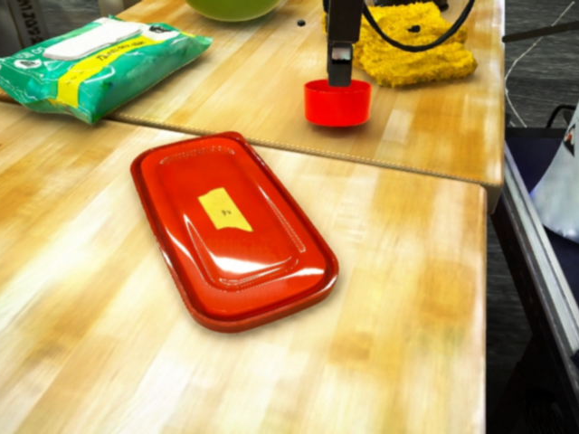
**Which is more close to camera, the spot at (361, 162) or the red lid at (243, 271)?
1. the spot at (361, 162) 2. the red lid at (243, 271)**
2.

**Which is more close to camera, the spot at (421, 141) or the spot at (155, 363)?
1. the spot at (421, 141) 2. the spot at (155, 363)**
2.

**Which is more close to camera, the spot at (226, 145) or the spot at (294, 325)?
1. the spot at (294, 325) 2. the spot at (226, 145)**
1.

